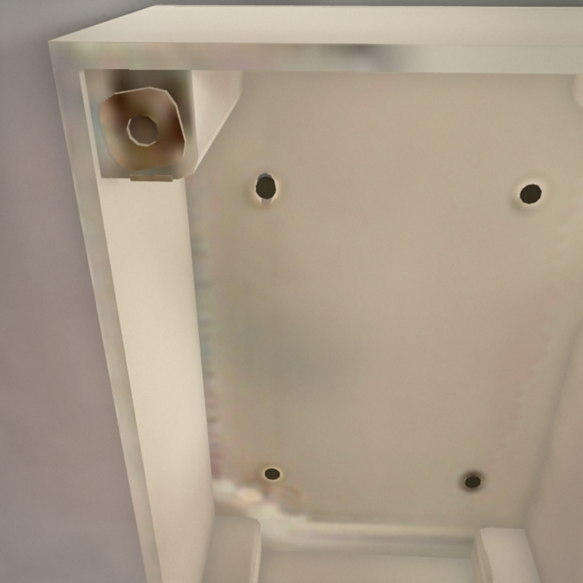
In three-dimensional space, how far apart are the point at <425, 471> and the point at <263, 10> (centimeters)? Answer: About 8.6 centimetres.
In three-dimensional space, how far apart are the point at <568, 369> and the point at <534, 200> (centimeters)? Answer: About 3.2 centimetres.
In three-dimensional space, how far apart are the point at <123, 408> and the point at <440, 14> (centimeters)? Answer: About 5.8 centimetres.
